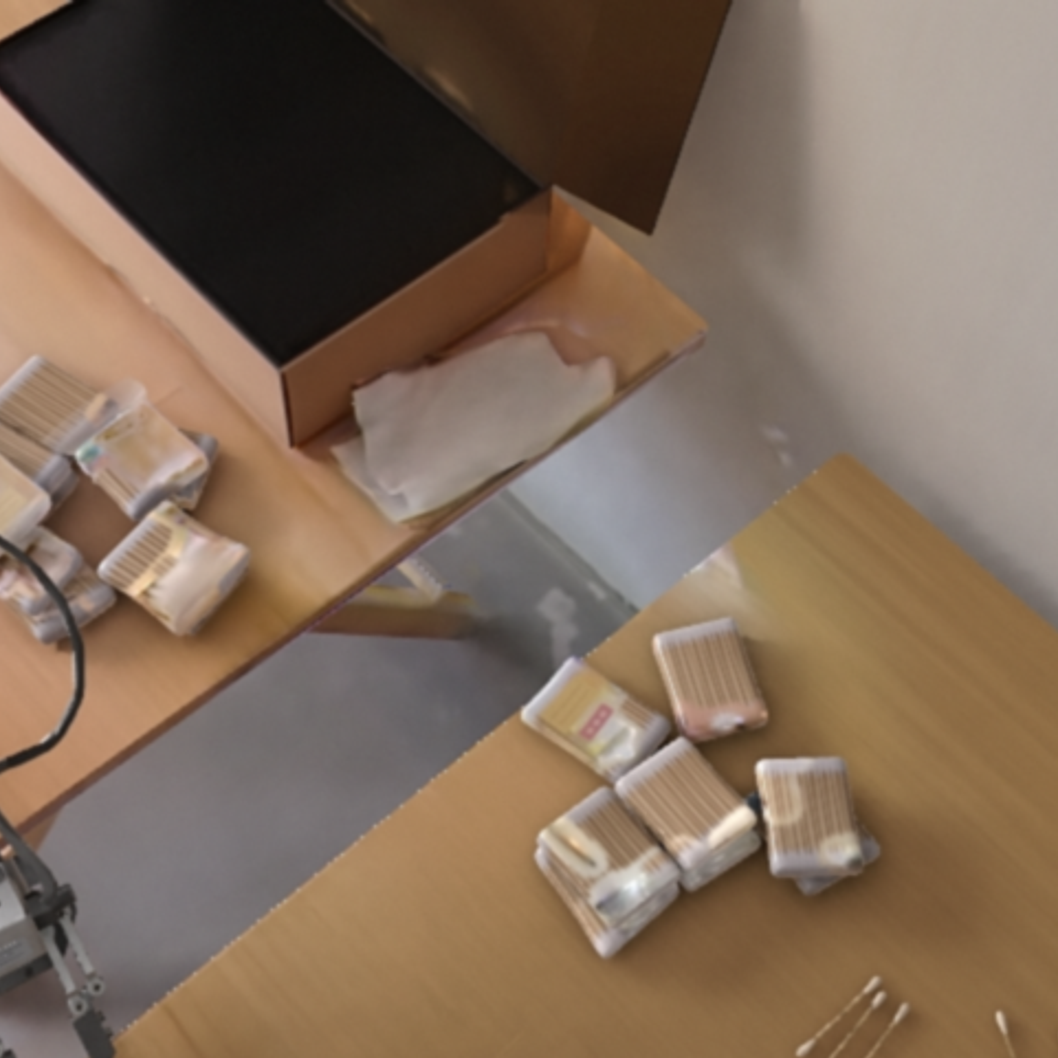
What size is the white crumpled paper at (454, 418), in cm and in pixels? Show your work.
Actual span ≈ 16.5 cm
Edges: (354, 477), (558, 358)
Span in pixels = sqrt((558 - 354)^2 + (477 - 358)^2) = 236 px
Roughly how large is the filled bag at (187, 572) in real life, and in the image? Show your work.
Actual span ≈ 7.2 cm
Edges: (132, 531), (221, 598)
Span in pixels = sqrt((221 - 132)^2 + (598 - 531)^2) = 111 px
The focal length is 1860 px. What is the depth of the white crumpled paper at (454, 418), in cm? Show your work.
Depth = focal length * actual span / span in pixels = 1860 * 16.5 / 236 = 130.0 cm
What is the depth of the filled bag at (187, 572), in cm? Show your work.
Depth = focal length * actual span / span in pixels = 1860 * 7.2 / 111 = 120.6 cm
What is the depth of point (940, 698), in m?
1.171
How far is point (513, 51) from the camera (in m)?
1.213
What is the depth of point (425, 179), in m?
1.254
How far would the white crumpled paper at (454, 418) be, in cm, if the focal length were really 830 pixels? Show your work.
Depth = focal length * actual span / span in pixels = 830 * 16.5 / 236 = 58.0 cm
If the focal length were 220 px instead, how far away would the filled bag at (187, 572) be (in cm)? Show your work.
Depth = focal length * actual span / span in pixels = 220 * 7.2 / 111 = 14.3 cm
